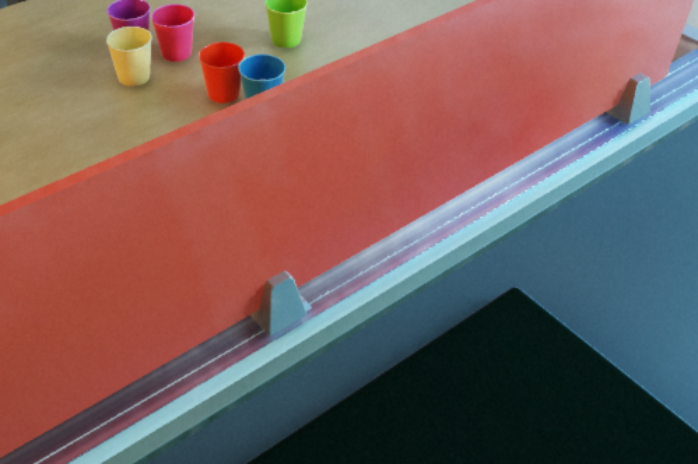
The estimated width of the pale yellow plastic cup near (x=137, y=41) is 0.2 feet.
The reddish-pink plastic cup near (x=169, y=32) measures 0.2 feet across.
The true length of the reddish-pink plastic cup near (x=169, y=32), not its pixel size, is 0.3 feet.
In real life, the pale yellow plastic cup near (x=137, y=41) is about 0.3 feet long.
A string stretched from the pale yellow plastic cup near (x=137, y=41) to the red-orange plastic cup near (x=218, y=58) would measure 0.5 feet.
